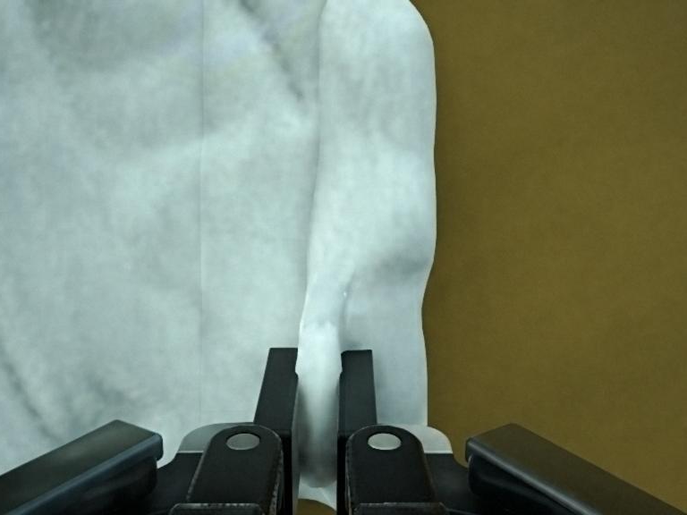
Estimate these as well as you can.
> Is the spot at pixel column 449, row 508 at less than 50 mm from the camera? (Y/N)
N.
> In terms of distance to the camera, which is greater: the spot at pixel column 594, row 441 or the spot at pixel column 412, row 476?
The spot at pixel column 594, row 441.
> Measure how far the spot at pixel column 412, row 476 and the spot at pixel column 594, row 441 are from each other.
138 mm.
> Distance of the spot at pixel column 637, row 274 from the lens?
226 mm.
